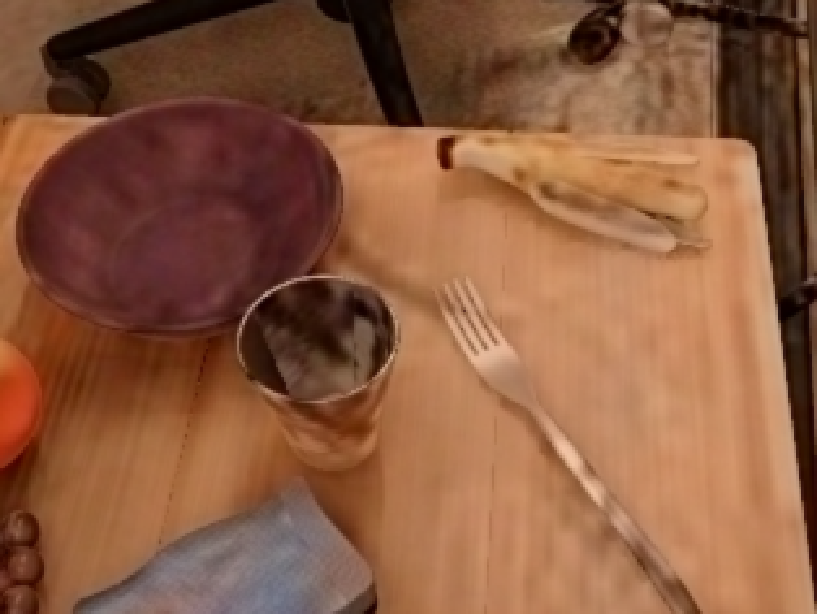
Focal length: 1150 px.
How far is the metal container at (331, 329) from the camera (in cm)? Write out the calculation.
True size ≈ 8.4 cm
Edges: (282, 283), (379, 437)
Apparent size = √((379 − 282)² + (437 − 283)²) = 182 px
Distance = focal length × true size / apparent size = 1150 × 8.4 / 182 = 53.1 cm
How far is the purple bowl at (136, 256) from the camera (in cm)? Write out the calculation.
True size ≈ 16.5 cm
Edges: (15, 218), (340, 218)
Apparent size = 340 − 15 = 325 px
Distance = focal length × true size / apparent size = 1150 × 16.5 / 325 = 58.4 cm
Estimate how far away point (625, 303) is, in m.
0.61
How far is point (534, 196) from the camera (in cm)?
63.4
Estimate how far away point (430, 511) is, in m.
0.53
